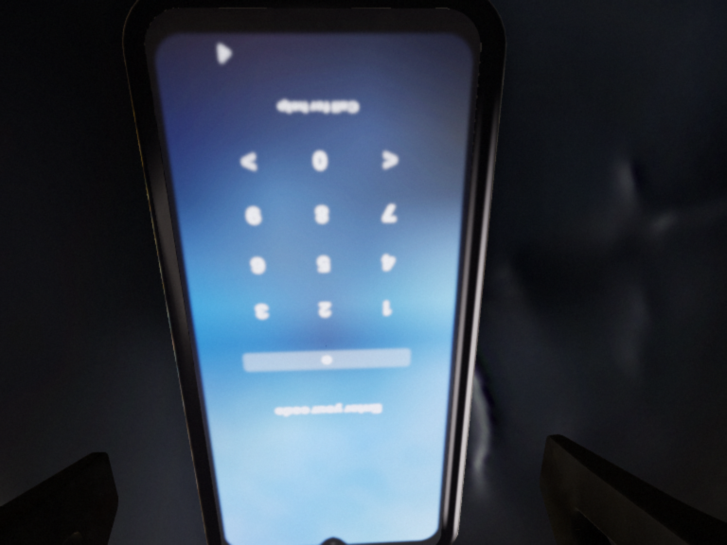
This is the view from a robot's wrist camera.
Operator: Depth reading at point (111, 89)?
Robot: 12.1 cm
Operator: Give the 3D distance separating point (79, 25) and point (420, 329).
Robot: 10.7 cm
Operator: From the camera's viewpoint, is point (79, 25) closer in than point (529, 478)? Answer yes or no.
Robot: yes
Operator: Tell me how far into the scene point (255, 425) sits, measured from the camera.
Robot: 14.9 cm
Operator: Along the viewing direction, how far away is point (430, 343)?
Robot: 14.2 cm
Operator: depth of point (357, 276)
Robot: 13.3 cm
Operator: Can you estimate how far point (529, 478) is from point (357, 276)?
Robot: 10.0 cm
